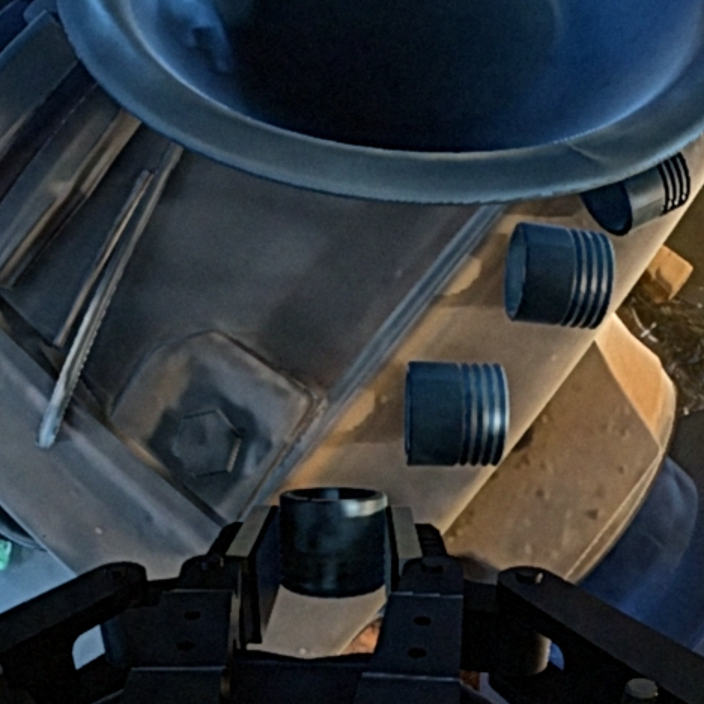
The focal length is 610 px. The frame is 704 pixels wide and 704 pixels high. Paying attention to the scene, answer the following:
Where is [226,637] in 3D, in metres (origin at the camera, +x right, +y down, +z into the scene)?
(-0.018, 0.040, 0.079)

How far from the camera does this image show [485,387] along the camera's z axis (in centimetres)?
15.2

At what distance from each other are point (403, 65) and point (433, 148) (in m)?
0.04

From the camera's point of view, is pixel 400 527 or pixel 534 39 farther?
pixel 534 39

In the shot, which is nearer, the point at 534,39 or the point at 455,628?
the point at 455,628

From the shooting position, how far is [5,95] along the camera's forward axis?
0.556 ft

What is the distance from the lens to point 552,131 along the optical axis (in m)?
0.18

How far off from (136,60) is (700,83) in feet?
0.45

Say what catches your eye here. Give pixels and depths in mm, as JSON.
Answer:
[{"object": "steel sleeve", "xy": [343, 555], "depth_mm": 144}]

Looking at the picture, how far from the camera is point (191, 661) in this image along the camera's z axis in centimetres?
7.2

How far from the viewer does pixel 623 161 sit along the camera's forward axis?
0.12 m

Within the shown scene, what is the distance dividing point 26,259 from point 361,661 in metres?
0.17

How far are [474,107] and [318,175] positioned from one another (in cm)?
9.5

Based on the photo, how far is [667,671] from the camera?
72 millimetres

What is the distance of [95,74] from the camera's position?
0.13 metres

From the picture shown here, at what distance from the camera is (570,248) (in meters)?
0.15

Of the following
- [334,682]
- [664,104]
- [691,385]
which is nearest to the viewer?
[334,682]

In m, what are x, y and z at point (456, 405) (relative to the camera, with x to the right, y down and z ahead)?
(0.026, 0.013, 0.149)
